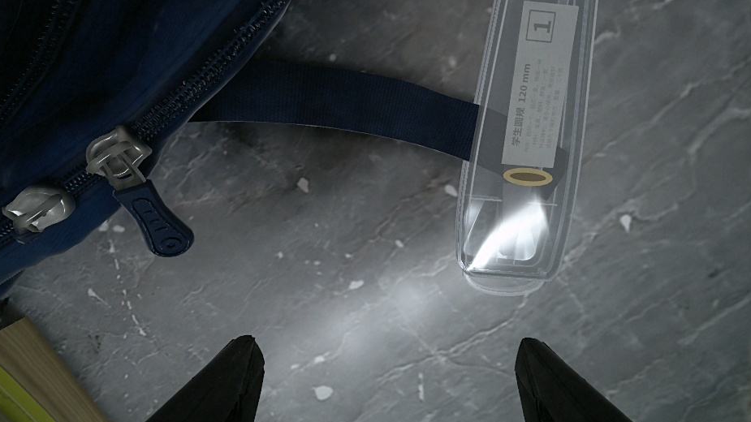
(1) Across and up/down, how far is the clear plastic case at <535, 20> from where the TCP is pointing?
Solution: right 2.0 inches, up 3.4 inches
(2) How far are the gripper fingertips from point <122, 322>?
Solution: 5.1 inches
(3) Compute the depth of the clear plastic case at <535, 20> in camera coordinates.
Solution: 4.6 inches
